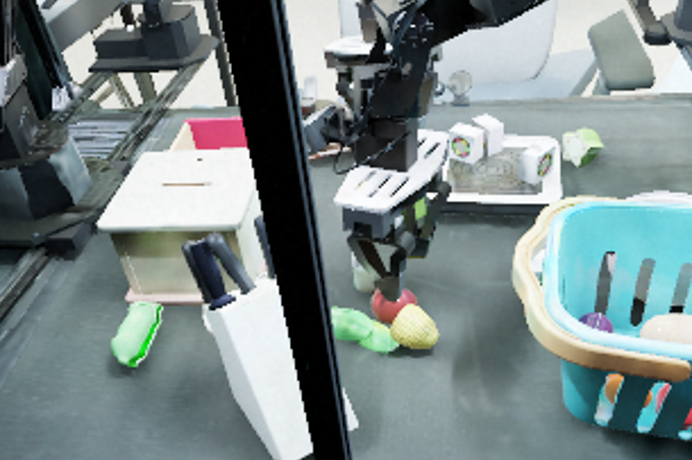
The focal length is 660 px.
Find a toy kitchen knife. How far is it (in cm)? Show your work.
Location: (241, 284)
Endpoints: (210, 233), (250, 292)
Span in pixels = √((250 − 210)² + (292 − 233)²) = 71 px
True span ≈ 5.5 cm
Distance = focal length × true span ÷ span in pixels = 660 × 5.5 ÷ 71 = 51.1 cm
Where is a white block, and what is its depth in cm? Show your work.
Location: (538, 152)
Endpoints: (533, 183), (540, 140)
Span in pixels = √((540 − 533)² + (183 − 140)²) = 44 px
True span ≈ 5.0 cm
Distance = focal length × true span ÷ span in pixels = 660 × 5.0 ÷ 44 = 75.0 cm
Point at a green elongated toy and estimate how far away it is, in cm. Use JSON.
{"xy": [123, 345], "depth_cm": 63.8}
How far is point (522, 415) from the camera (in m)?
0.57
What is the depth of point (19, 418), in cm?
62.4
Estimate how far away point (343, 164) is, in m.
0.92
